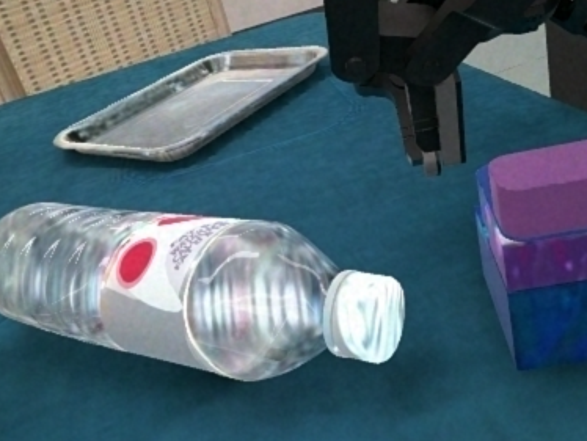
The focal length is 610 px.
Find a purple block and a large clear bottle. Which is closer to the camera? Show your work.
Purple block: at (537, 184), depth ≈ 20.2 cm
Large clear bottle: at (217, 289), depth ≈ 22.6 cm
Compare the depths: 20.2 < 22.6
Closer: purple block
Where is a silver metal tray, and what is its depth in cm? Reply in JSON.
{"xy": [222, 99], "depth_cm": 62.9}
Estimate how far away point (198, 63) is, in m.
0.72
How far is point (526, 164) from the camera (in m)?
0.22
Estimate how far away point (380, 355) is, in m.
0.22
